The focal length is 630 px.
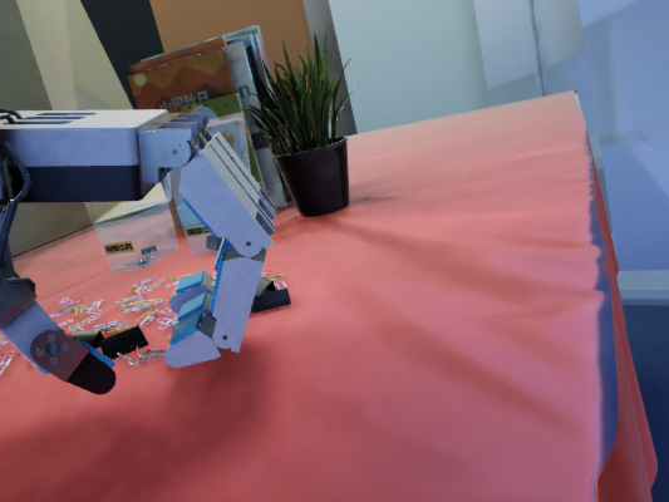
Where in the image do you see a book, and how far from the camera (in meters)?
(220,40), 0.790 meters

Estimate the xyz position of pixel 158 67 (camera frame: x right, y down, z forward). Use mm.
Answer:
(-229, -239, 811)

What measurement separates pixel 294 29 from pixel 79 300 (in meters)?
1.400

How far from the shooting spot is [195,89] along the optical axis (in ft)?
2.630

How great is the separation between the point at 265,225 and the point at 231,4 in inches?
66.48

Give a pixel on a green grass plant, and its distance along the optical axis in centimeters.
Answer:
[316,171], 71.8 centimeters

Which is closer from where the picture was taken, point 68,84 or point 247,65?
point 247,65

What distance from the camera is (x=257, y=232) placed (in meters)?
0.334

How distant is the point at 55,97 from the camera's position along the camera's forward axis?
1.081 m

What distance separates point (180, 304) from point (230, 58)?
0.470 m

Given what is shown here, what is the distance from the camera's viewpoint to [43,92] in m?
1.011

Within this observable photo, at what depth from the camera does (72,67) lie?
1359mm

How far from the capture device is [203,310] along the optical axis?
380 mm

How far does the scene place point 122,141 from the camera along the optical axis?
12.15 inches

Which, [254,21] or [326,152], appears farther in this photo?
[254,21]

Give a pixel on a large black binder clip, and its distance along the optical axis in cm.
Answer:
(279, 295), 46.7 cm

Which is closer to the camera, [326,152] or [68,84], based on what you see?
[326,152]

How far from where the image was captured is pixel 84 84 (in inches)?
55.11

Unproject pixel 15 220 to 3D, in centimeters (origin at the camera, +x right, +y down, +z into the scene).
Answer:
(-49.2, -4.7, 95.2)

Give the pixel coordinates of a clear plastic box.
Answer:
[147, 234]

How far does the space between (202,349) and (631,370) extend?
0.386 meters
